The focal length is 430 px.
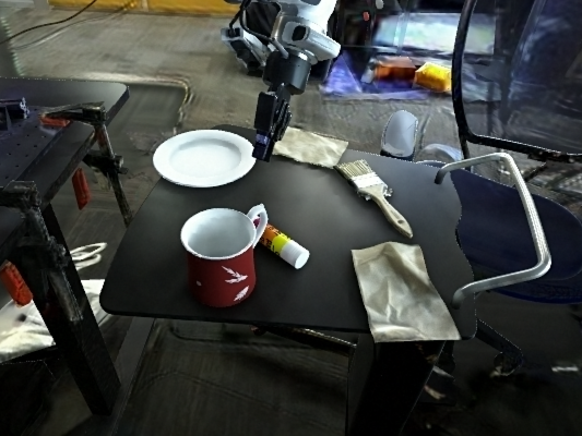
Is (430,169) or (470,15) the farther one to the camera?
(470,15)

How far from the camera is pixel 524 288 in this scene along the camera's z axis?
95.8 cm

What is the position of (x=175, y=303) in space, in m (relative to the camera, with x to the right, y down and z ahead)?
(-0.154, 0.114, 0.568)

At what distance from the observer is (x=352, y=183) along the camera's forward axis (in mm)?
775

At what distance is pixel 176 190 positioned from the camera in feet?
2.46

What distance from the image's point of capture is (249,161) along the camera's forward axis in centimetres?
80.7

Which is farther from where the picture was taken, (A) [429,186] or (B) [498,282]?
(A) [429,186]

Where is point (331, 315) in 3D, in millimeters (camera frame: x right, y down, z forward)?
(52, 128, 569)

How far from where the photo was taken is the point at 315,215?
72.1cm

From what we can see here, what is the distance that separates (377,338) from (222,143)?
0.51m

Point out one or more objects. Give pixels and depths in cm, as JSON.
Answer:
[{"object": "wrinkled beige sheet", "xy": [394, 313], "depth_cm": 56.7}, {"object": "white plate", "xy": [232, 162], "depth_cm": 82.0}, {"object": "paint brush", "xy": [363, 178], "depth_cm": 78.4}, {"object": "glue stick", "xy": [277, 240], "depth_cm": 62.9}]

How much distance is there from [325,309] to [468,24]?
1010 millimetres

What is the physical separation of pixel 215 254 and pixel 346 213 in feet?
0.78

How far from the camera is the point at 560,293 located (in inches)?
37.49

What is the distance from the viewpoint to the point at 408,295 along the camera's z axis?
59.6 cm

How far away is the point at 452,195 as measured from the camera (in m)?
0.78

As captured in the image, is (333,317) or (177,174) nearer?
(333,317)

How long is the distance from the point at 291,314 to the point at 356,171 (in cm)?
33.7
